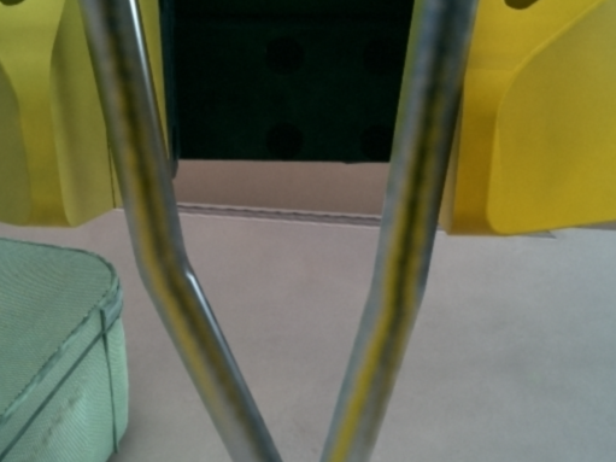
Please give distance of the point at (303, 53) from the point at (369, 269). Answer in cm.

Close to 49.7 centimeters.

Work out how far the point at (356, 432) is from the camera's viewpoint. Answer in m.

The point at (356, 432) sits about 0.084 meters away.

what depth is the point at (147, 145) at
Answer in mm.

74 millimeters or so.

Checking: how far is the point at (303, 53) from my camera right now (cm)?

15.1 centimeters.

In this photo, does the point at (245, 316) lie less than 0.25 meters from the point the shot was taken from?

No.

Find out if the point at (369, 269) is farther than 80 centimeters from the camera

No.

